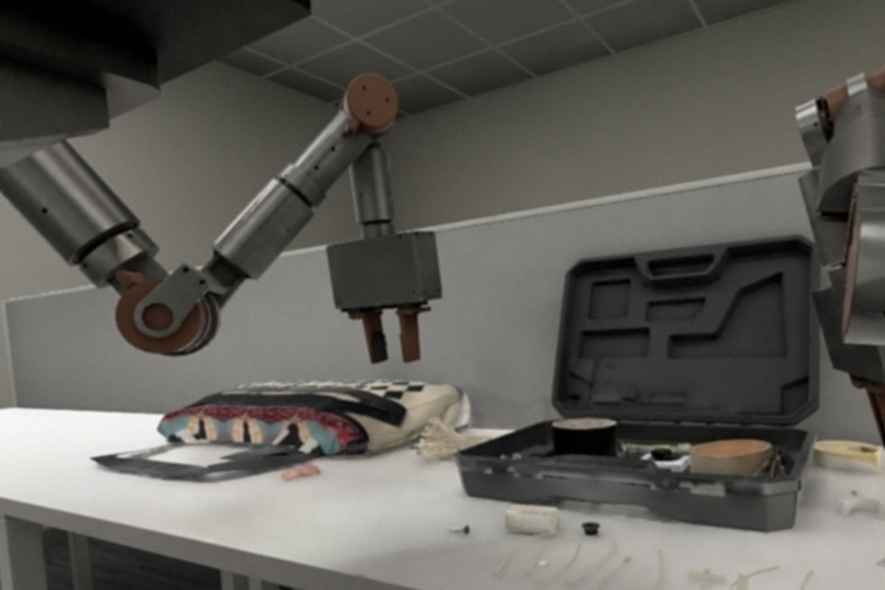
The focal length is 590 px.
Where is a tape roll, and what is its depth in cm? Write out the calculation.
Location: (714, 456)
Opposite edges: (690, 457), (768, 457)
Size in the image = 768 − 690 = 78 px
Physical size ≈ 8.4 cm
Distance = focal length × physical size / size in the image = 590 × 8.4 / 78 = 63.5 cm
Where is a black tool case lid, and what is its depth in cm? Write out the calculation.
Location: (655, 360)
Opposite edges: (559, 326), (820, 330)
Size in the image = √((820 − 559)² + (330 − 326)²) = 261 px
Physical size ≈ 37.5 cm
Distance = focal length × physical size / size in the image = 590 × 37.5 / 261 = 84.8 cm
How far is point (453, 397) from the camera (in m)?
1.082
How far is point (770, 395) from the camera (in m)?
0.778
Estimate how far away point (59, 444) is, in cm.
124.7
